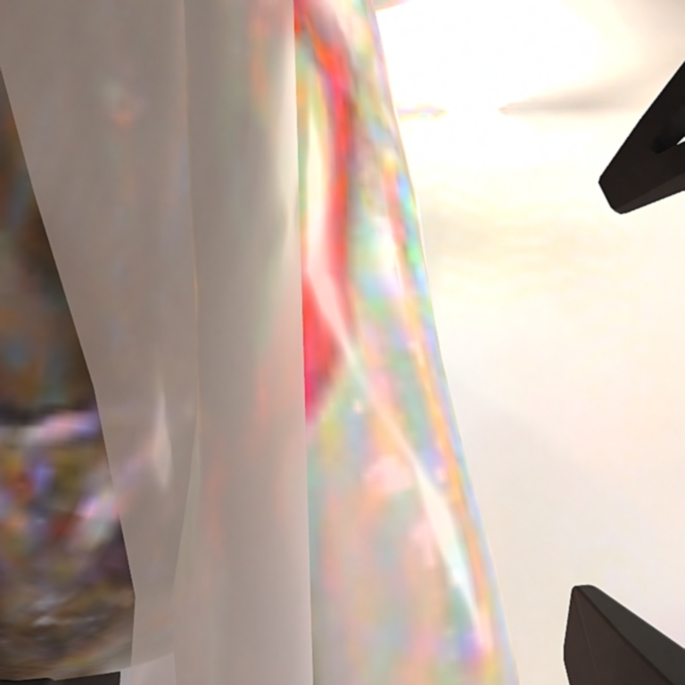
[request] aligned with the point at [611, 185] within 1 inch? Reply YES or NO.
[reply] NO
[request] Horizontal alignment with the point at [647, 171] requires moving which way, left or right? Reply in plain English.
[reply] From the hand's current position, the point at [647, 171] is to the right.
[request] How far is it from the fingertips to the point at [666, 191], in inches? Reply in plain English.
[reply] The point at [666, 191] sits 4.9 inches from the gripper's fingertips.
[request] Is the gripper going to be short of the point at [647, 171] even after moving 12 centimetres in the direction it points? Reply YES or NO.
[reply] NO
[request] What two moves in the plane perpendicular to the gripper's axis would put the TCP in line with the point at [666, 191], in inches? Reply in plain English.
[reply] To line the gripper up with the point at [666, 191] in its own frame, it should move 3.0 inches right and 1.7 inches up.
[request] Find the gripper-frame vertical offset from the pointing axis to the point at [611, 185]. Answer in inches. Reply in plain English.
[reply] The TCP, moving up or down in the gripper's frame to center on the point at [611, 185], needs to go 1.6 inches up.
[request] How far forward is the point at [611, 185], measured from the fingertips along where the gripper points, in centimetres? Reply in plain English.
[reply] For the fingertips to be even with the point at [611, 185], the arm must advance 10.1 centimetres.
